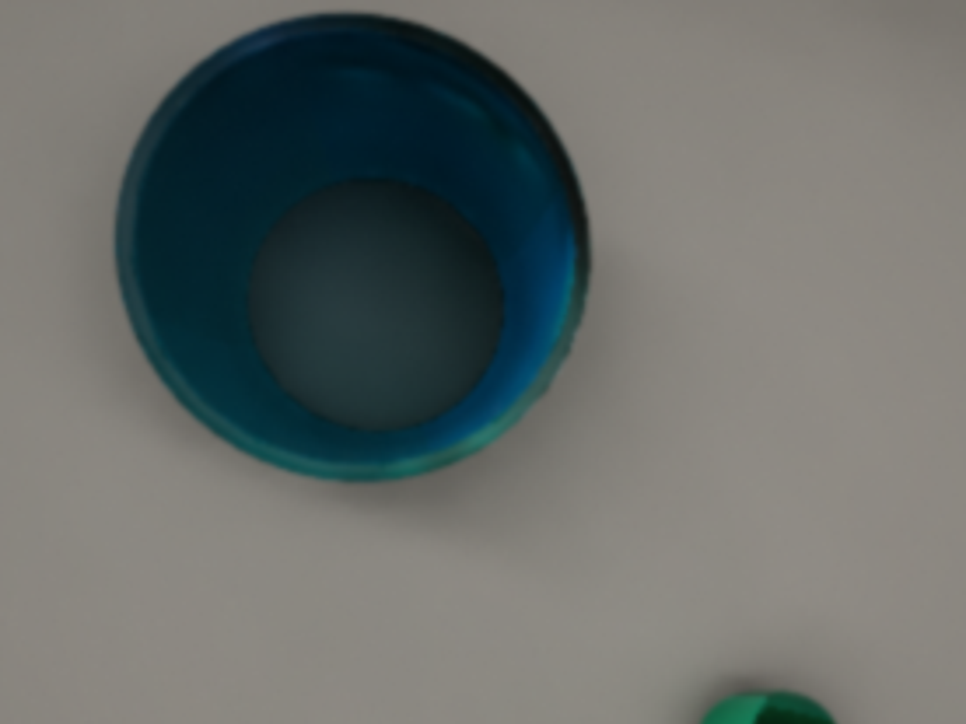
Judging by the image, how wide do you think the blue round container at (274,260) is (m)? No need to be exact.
0.11
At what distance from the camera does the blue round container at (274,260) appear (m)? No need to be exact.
0.28
